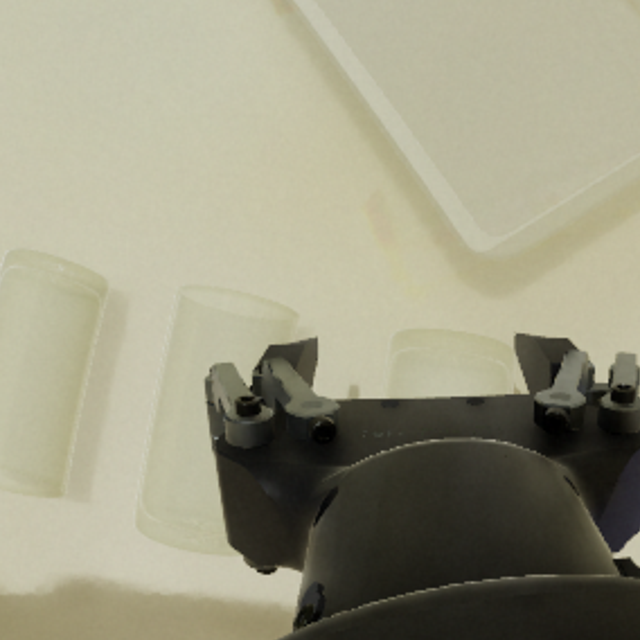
Q1. How far away from the viewer does the clear glass at (x=55, y=298) sit (centimetres)? A rough figure will do. Reply in plain English.
A1. Maybe 28 cm.

Q2. Depth to the surface at (x=348, y=499), please. [centimetres] A rough figure will do. Reply in plain English.
A2. I'd say 9 cm.

Q3. Estimate how far from the lens the clear plastic tray at (x=611, y=32) is. [centimetres] A rough figure will do. Reply in plain English.
A3. About 35 cm.

Q4. How far from the camera would you say the surface at (x=262, y=424) is (centimetres)? A rough figure will do. Reply in plain English.
A4. 12 cm, roughly.

Q5. What's the spatial distance between the clear glass at (x=55, y=298) and the surface at (x=267, y=363) (centimetres)? A rough figure will do. Reply in plain English.
A5. The distance is about 17 cm.

Q6. camera distance: the surface at (x=267, y=363) less than the surface at (x=445, y=433)? Yes or no?
A6. No.

Q7. Along the viewing direction, how far away is the surface at (x=478, y=548) (centimetres)? A rough figure will do. Reply in plain English.
A7. The surface at (x=478, y=548) sits about 6 cm away.

Q8. If I'm looking through this camera, how far away is the surface at (x=463, y=411) (centimetres)? A rough figure will do. Reply in plain English.
A8. The camera is 13 cm from the surface at (x=463, y=411).

